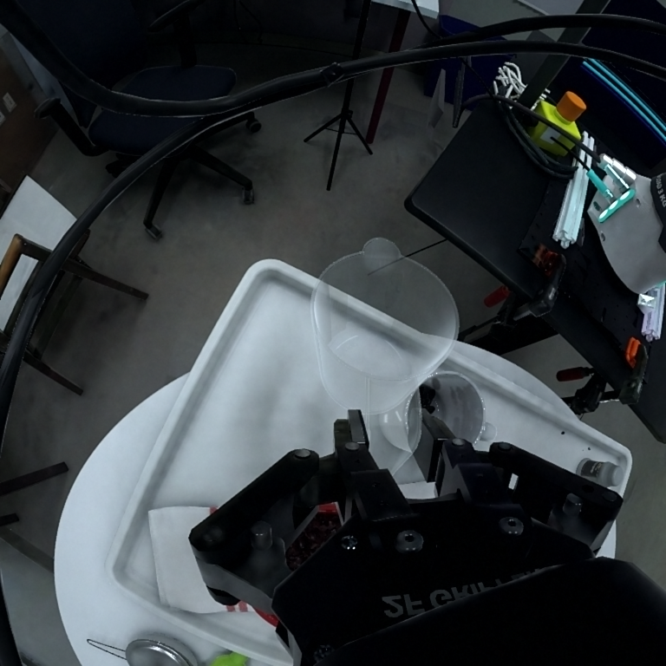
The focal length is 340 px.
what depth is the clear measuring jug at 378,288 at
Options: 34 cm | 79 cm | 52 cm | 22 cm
22 cm
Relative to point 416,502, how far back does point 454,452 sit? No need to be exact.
3 cm
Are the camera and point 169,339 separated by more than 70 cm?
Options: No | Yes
Yes
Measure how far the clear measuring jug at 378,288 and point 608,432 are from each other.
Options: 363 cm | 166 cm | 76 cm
166 cm
